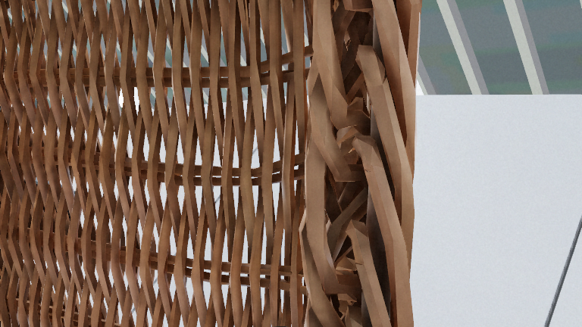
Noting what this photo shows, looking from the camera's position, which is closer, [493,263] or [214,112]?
[214,112]

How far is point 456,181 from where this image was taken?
0.556 m

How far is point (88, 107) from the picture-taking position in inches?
6.37

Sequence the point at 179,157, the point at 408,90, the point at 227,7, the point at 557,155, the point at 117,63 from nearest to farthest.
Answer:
1. the point at 408,90
2. the point at 227,7
3. the point at 117,63
4. the point at 557,155
5. the point at 179,157

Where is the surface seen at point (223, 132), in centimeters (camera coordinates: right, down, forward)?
(-1.7, -0.8, 14.5)

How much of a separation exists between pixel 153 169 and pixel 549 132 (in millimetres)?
490

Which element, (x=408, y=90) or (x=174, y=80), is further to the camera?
(x=174, y=80)

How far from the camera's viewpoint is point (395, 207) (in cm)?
7.9

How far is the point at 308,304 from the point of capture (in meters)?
0.087

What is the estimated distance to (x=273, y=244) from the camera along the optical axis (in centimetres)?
14.4

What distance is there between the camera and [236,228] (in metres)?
0.146

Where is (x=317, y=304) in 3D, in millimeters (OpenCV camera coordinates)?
(4, 20, 84)

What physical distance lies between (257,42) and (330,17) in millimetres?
59

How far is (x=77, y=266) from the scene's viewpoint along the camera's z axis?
0.558 ft

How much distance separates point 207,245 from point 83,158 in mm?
498

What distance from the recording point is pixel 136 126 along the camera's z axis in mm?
154

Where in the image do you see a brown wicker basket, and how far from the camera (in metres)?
(373, 82), 0.075 metres

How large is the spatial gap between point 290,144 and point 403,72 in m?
0.064
